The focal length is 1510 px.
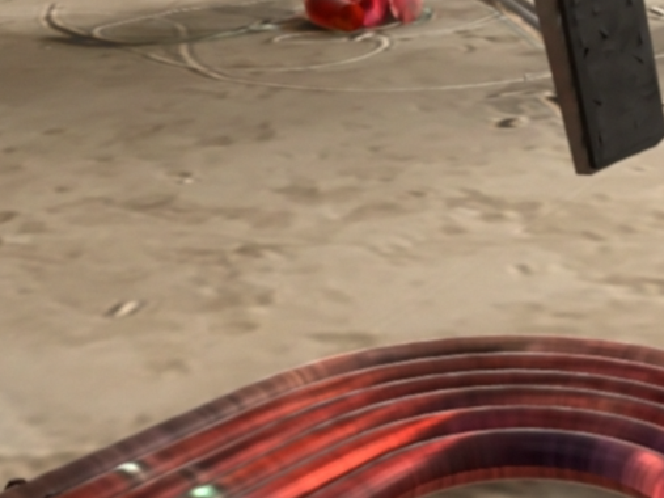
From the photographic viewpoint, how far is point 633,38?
0.320 m

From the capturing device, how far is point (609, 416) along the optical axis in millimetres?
421

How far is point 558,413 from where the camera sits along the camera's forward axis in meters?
0.426

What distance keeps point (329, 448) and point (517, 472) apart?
52mm

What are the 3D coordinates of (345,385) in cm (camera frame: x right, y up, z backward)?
(0.4, -4.2, -46.0)

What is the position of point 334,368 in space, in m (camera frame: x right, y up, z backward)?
(0.001, -0.037, -0.474)

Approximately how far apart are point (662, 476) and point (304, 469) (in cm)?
9.3

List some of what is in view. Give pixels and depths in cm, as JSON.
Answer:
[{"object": "dark rod", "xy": [520, 17], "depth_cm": 108.3}]

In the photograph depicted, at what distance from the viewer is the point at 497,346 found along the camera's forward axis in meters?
0.483

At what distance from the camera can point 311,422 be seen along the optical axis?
1.434 feet

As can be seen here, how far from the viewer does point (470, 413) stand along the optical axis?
43.0 cm

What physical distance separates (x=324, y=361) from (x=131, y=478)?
0.089 metres

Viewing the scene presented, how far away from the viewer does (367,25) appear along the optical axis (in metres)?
1.115

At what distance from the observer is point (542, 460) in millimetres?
409
